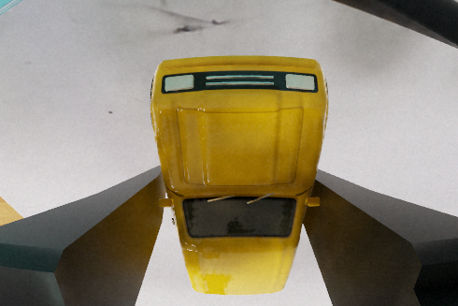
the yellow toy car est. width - 1.6 inches
